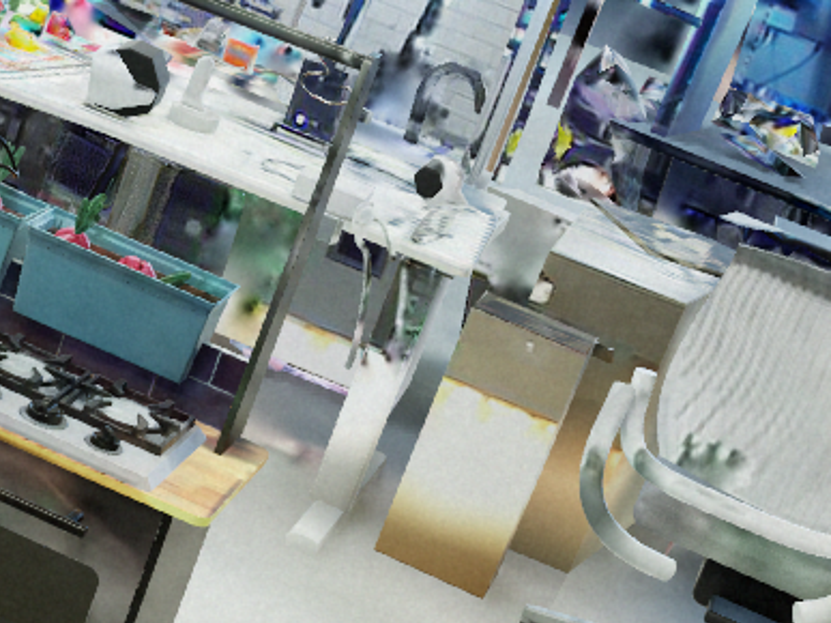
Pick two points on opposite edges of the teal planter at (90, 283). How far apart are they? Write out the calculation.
Real size ≈ 25.1 cm
Endpoints: (25, 255), (212, 335)
Size in pixels = √((212 - 25)² + (335 - 255)²) = 203 px
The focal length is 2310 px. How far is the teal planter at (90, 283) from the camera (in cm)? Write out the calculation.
Distance = focal length × real size / size in pixels = 2310 × 25.1 / 203 = 285.6 cm
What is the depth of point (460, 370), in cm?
404.3
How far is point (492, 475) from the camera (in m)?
4.070
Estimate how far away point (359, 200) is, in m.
3.871
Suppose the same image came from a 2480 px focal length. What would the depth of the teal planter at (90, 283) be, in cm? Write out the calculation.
Distance = focal length × real size / size in pixels = 2480 × 25.1 / 203 = 306.6 cm
